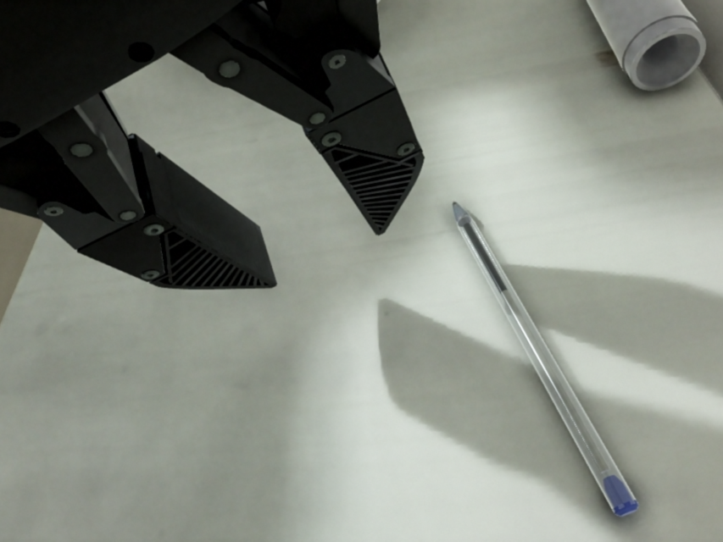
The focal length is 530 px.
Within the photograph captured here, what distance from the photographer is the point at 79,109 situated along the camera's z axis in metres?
0.098

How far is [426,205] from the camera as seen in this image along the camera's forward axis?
25.4 cm

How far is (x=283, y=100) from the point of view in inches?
4.42

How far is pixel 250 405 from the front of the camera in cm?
21.2

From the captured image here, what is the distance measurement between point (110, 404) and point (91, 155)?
15.3 cm

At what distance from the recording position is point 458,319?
0.215 meters

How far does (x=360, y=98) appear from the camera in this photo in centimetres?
12.1

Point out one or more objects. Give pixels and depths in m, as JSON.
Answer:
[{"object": "clear pen", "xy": [588, 439], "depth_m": 0.172}]

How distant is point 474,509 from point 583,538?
1.32 inches

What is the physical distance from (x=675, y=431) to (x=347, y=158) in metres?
0.141

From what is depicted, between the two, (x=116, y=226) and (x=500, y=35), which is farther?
(x=500, y=35)

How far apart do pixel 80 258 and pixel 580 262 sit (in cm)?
25.1

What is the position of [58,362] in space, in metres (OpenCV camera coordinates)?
(-0.142, 0.043, 0.245)

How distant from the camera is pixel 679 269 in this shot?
20.8cm

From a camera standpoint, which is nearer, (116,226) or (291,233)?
(116,226)

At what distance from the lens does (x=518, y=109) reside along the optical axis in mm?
280

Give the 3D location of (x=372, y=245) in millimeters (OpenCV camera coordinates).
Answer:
(5, -12, 247)

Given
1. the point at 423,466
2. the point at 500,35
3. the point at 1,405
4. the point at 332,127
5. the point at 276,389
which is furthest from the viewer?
the point at 500,35
